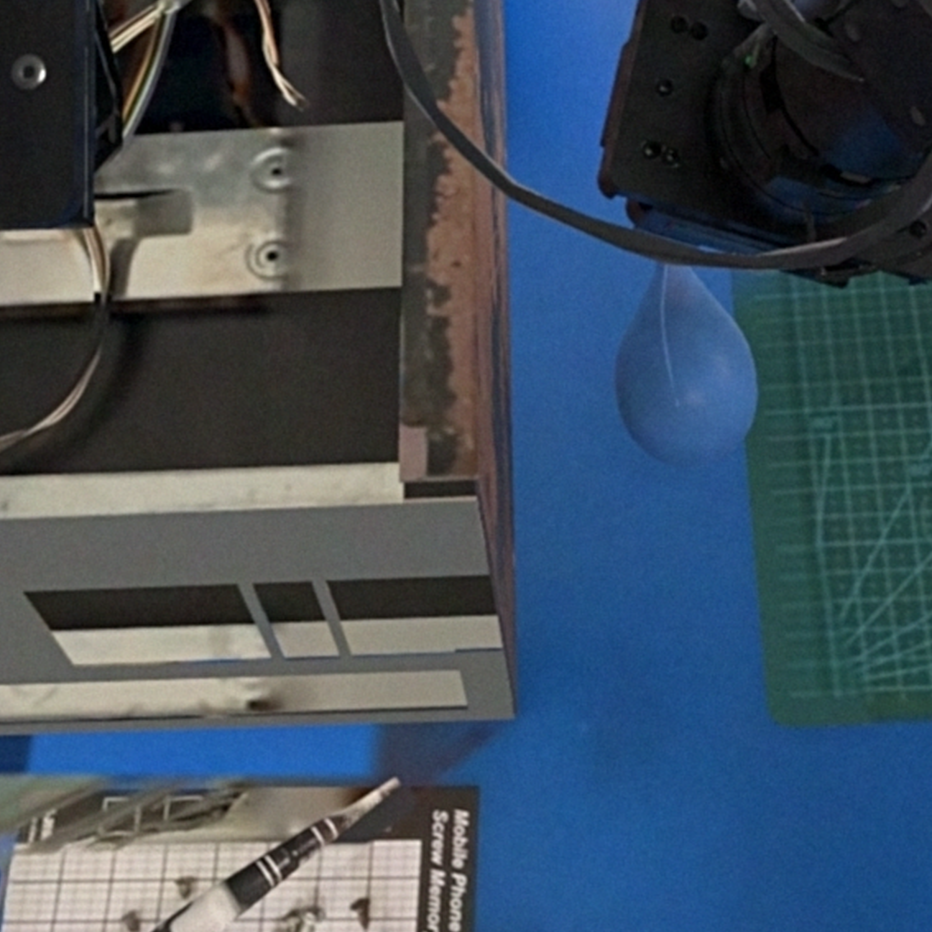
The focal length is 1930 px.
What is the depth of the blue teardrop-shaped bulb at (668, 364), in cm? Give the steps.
Real size ≈ 4.4 cm
Edge pixels: (615, 364), (754, 364)
Size in the image = 754 − 615 = 139 px
Distance = focal length × real size / size in the image = 1930 × 4.4 / 139 = 61.1 cm
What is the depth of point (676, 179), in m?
0.536
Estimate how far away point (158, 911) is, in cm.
59.1
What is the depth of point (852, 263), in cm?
56.4
